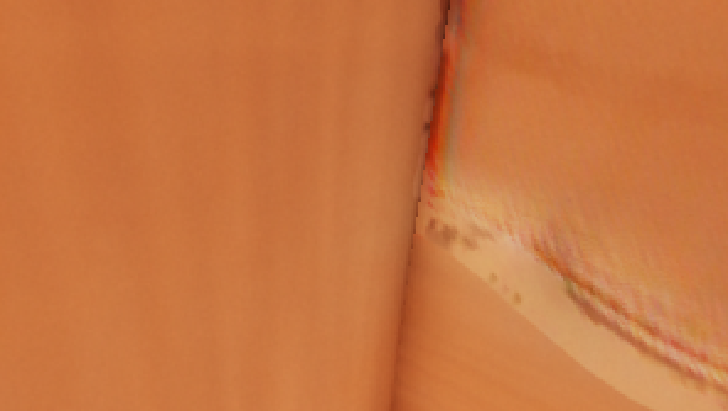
How far is point (441, 136) from point (47, 289)? Measure in cm.
Answer: Approximately 6.7cm.
Find the distance between point (429, 193) and the camera. Measure in cm.
Answer: Approximately 11.0cm.
Could you estimate how far point (357, 168) is from the camera? Measure in cm.
Answer: Approximately 9.4cm.
Find the depth of point (47, 289). Measure in cm.
Answer: Approximately 6.4cm.
What's the depth to point (448, 390)? Measure in cm.
Answer: Approximately 12.3cm.
What's the camera's distance to point (448, 212)? Measure in cm.
Answer: Approximately 10.8cm.
How much distance separates the camera from point (441, 136)? Measure in cm.
Answer: Approximately 10.4cm.
I'd like the distance from the camera to point (463, 237). Measure in cm.
Answer: Approximately 10.7cm.
